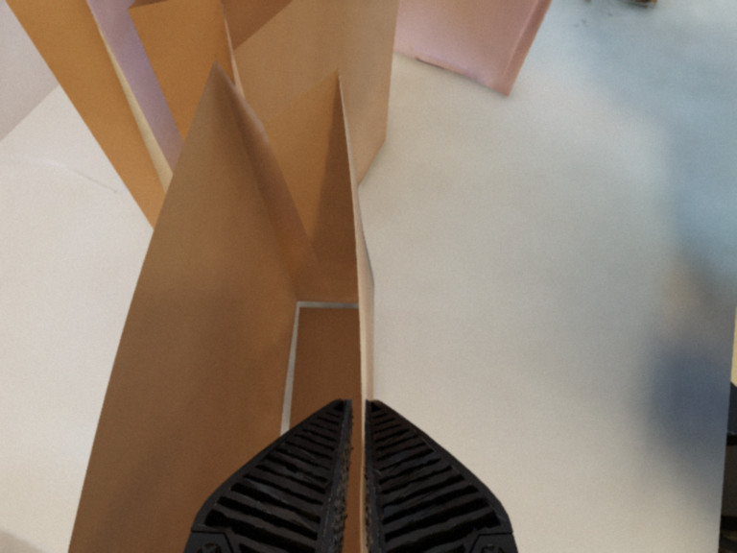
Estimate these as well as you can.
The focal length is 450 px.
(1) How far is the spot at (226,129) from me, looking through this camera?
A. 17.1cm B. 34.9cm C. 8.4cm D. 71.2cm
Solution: A. 17.1cm
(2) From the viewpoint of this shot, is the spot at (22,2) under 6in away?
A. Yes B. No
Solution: B. No
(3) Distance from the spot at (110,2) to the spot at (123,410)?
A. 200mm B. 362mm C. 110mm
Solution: A. 200mm
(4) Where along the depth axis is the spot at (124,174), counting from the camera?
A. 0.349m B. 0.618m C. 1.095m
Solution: A. 0.349m
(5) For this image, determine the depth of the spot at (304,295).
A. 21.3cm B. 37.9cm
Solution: B. 37.9cm
